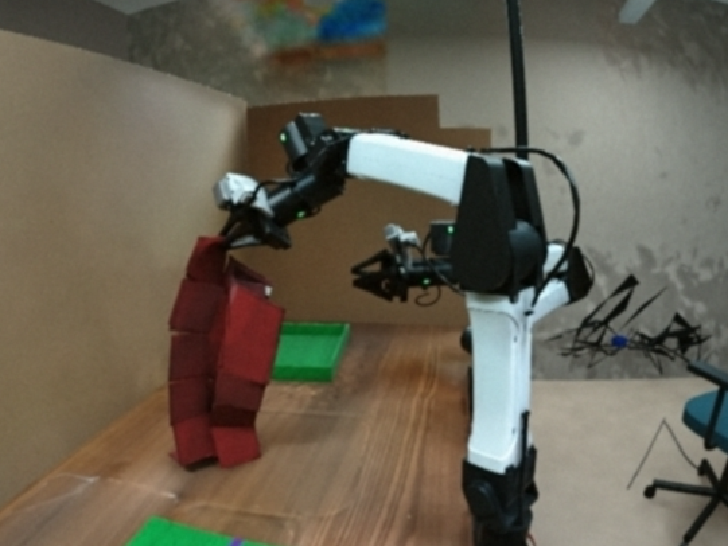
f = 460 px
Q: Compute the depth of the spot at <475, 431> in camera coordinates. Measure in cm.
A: 46.2 cm.
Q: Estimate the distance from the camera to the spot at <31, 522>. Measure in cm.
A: 50.6 cm.
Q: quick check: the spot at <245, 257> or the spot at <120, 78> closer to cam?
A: The spot at <120, 78>.
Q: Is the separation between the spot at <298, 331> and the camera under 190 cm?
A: Yes.
